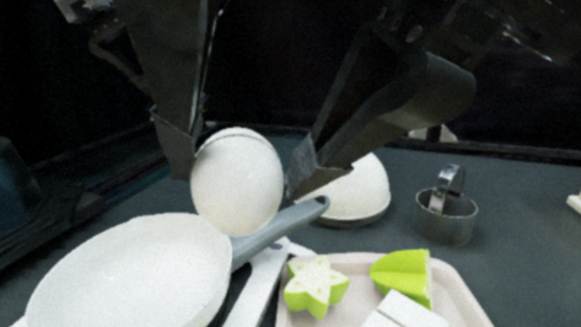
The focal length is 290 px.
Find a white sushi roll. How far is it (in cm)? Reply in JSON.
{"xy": [404, 311], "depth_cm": 18.2}
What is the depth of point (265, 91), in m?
0.601
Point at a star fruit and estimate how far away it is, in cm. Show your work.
Position in the image: (321, 280)
Edge pixels: (287, 262), (331, 305)
Span in the image = sqrt((331 - 287)^2 + (305 - 262)^2) = 62 px
Physical span: about 4.6 cm
Depth = focal length * physical span / span in the image = 290 * 4.6 / 62 = 21.5 cm
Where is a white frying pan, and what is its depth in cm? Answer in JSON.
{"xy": [130, 321], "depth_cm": 18.5}
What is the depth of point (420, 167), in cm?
45.1
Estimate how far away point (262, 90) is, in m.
0.603
